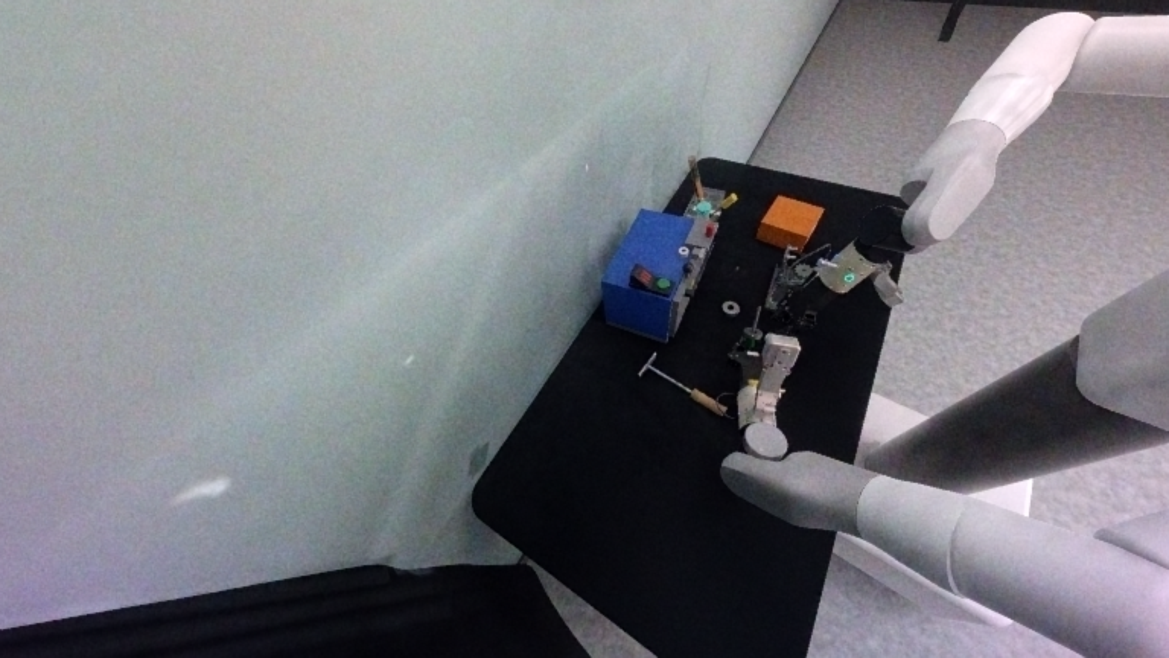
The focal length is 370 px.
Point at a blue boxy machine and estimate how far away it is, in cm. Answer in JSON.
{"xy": [643, 297], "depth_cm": 73.9}
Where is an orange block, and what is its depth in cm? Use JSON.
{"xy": [793, 227], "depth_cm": 90.7}
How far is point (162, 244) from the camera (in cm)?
23.6
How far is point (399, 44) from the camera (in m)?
0.312
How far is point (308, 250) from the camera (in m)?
0.312
